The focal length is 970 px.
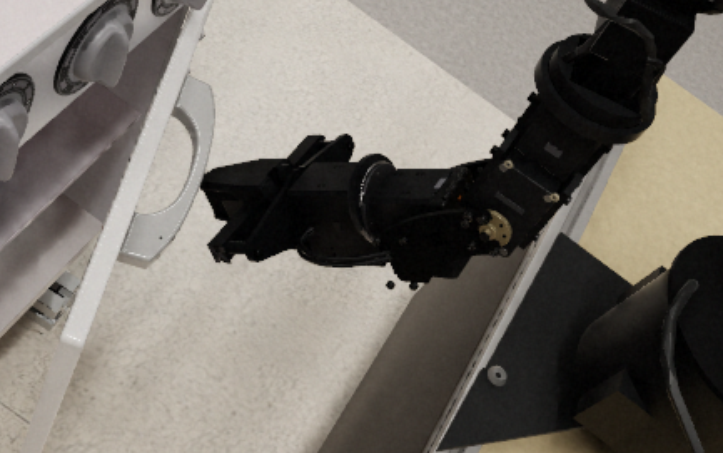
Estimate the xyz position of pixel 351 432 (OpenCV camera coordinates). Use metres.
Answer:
(-0.008, 0.163, 0.764)

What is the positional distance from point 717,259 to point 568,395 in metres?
0.104

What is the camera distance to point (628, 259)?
61.6cm

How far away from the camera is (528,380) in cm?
50.3

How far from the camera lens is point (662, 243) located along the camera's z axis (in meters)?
0.637

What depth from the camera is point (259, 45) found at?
110.4cm

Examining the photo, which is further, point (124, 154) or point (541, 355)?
point (124, 154)

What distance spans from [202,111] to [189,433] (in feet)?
1.265

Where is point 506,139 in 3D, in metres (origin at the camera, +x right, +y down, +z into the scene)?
(0.059, -0.035, 0.397)

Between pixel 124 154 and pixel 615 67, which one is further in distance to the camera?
pixel 124 154

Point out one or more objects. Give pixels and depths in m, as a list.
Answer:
- oven door [119,233]: 0.449 m
- stove knob [102,42]: 0.424 m

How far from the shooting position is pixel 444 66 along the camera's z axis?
1.213 m

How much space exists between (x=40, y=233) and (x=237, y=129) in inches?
12.92

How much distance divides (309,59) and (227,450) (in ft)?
1.607

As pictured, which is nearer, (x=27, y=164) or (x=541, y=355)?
(x=541, y=355)

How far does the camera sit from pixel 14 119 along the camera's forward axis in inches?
15.21

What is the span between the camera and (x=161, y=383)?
84.0cm

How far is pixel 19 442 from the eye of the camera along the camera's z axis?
2.507ft
